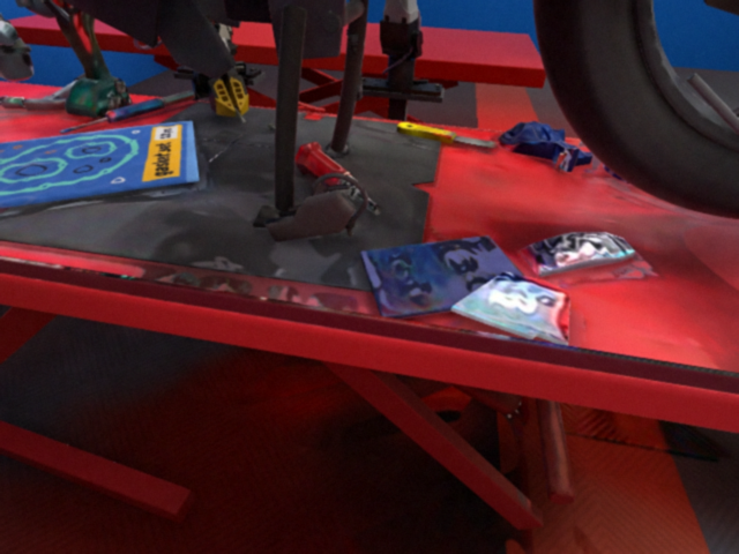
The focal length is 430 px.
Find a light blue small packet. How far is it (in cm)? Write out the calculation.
Pixel: (550, 308)
Opposite edges: (471, 293), (569, 317)
Apparent size = √((569 - 471)² + (317 - 293)²) = 101 px
Physical size ≈ 9.4 cm
Distance = focal length · physical size / apparent size = 430 · 9.4 / 101 = 40.0 cm
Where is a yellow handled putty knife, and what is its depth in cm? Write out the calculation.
Pixel: (441, 134)
Opposite edges: (397, 126), (494, 146)
Apparent size = √((494 - 397)² + (146 - 126)²) = 99 px
Physical size ≈ 18.1 cm
Distance = focal length · physical size / apparent size = 430 · 18.1 / 99 = 78.6 cm
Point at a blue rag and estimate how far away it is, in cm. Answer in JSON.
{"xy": [524, 141], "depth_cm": 74.3}
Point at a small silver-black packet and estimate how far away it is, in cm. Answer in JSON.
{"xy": [605, 245], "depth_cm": 51.1}
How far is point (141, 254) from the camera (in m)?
0.481
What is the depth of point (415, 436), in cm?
59.4
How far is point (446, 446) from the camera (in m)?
0.594
